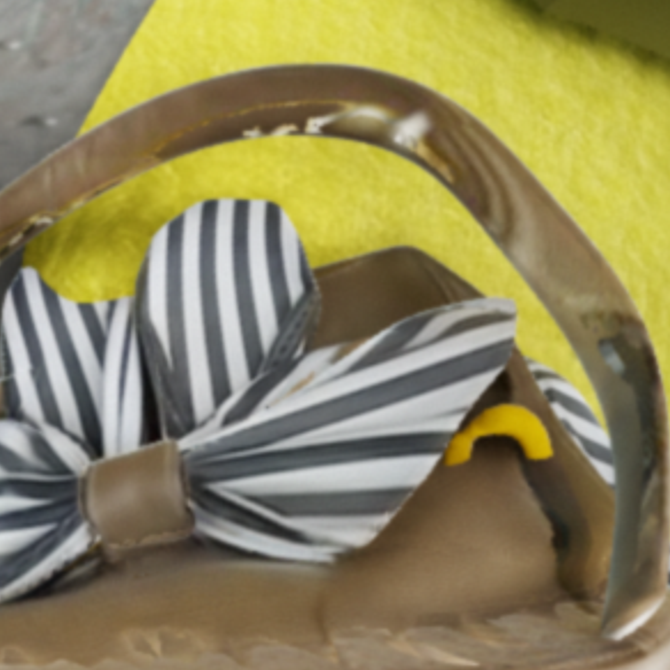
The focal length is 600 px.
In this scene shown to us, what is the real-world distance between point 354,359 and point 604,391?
0.052m

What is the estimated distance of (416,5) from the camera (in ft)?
0.684

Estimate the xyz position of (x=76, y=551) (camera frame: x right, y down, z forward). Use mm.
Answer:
(-53, 42, 109)

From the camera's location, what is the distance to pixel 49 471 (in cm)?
12.9

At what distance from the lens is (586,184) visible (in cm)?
21.9

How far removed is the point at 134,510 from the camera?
4.39 inches

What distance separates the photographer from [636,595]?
0.060m

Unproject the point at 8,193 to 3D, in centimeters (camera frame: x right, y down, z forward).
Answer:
(-10.0, -4.8, 16.6)

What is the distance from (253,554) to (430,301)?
0.094 m

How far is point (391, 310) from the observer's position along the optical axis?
17.3cm

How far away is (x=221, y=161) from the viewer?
210 millimetres

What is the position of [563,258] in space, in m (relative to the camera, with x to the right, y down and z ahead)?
(0.046, -0.017, 0.117)

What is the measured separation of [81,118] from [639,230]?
22.1 centimetres

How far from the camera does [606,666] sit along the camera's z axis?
0.204ft

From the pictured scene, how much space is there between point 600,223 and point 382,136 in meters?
0.114

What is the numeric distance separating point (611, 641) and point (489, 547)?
0.027 meters

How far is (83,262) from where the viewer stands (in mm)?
190
